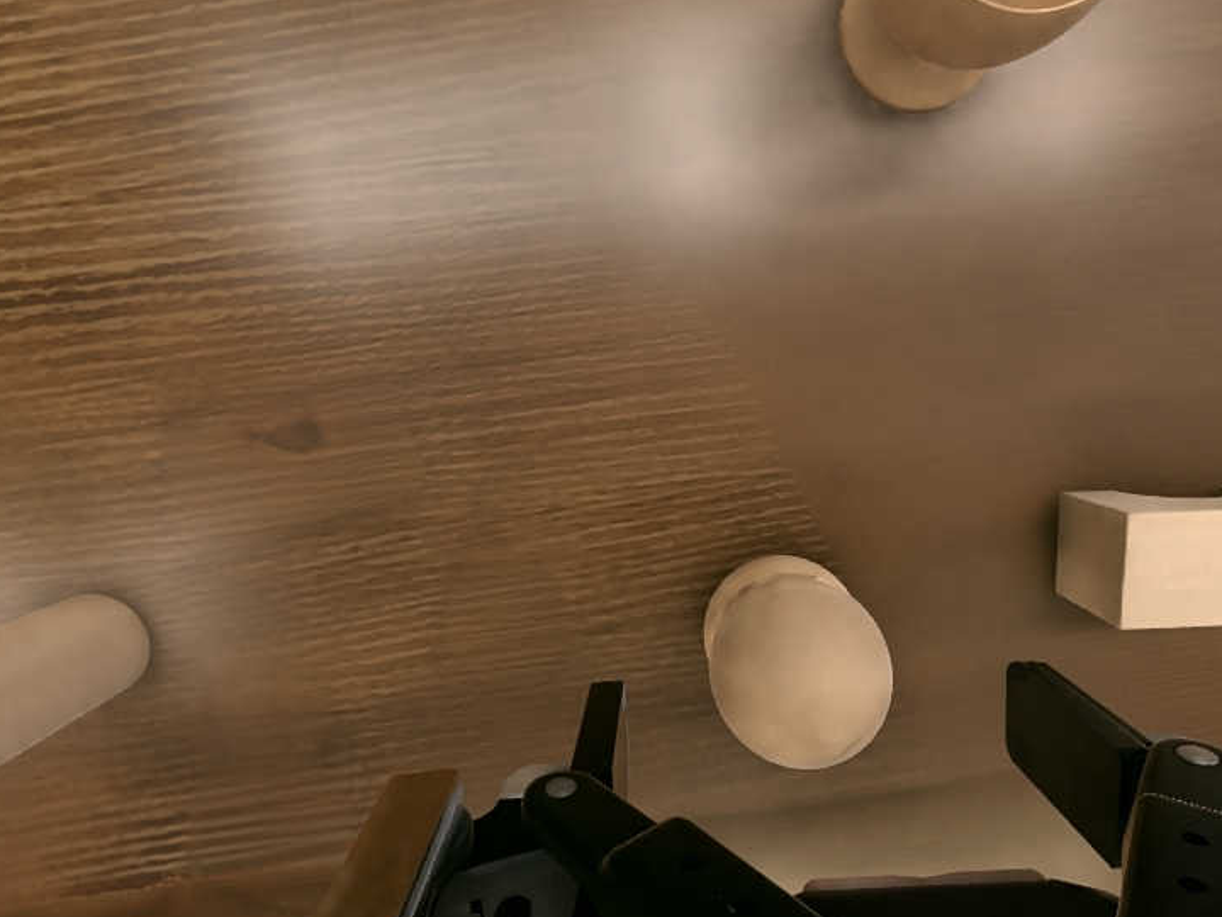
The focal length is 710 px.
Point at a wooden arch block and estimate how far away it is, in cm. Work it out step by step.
Location: (1175, 549)
Opposite edges: (1214, 497), (1218, 624)
Span in pixels = sqrt((1218 - 1214)^2 + (624 - 497)^2) = 127 px
Physical span ≈ 3.1 cm
Distance = focal length * physical span / span in pixels = 710 * 3.1 / 127 = 17.3 cm
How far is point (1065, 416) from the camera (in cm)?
19.5
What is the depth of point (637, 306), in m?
0.189
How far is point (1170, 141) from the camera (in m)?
0.185
